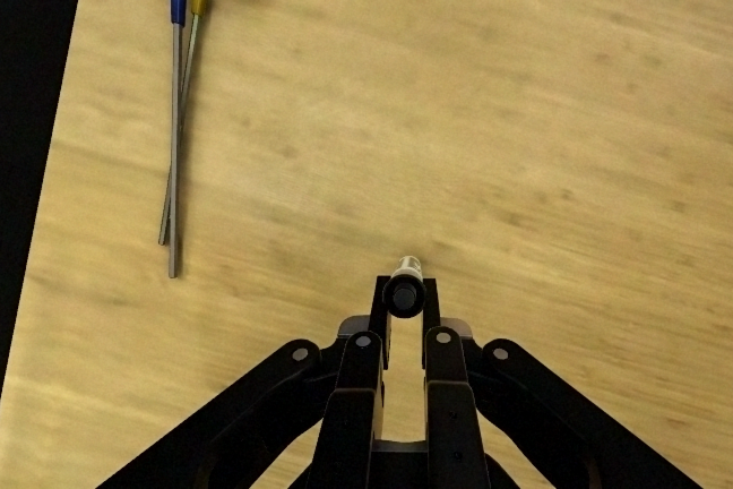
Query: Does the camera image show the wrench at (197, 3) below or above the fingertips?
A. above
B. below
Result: A.
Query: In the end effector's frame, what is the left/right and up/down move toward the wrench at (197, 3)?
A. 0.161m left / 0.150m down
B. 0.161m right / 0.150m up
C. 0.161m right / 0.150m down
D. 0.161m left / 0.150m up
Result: D.
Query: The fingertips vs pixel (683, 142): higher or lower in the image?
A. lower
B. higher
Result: A.
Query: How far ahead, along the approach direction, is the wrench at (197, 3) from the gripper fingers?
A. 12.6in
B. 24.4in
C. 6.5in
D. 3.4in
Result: C.
